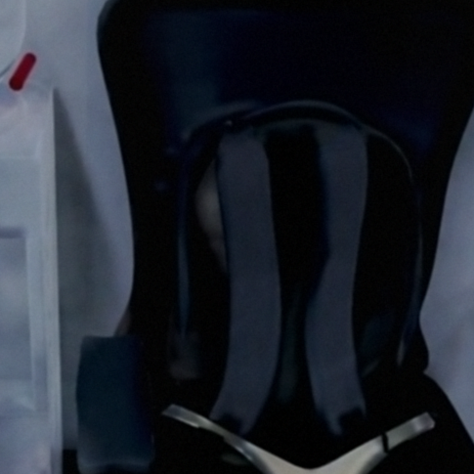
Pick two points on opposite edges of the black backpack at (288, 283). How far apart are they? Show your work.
Actual size ≈ 33.4 cm
Edge pixels: (177, 270), (420, 299)
Size in the image = √((420 − 177)² + (299 − 270)²) = 245 px
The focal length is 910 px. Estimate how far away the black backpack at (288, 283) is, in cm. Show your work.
Depth = focal length × actual size / size in the image = 910 × 33.4 / 245 = 124.1 cm
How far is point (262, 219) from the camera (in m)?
1.148
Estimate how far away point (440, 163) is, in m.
1.250
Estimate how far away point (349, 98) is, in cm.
122.7
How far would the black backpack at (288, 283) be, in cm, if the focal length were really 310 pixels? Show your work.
Depth = focal length × actual size / size in the image = 310 × 33.4 / 245 = 42.3 cm
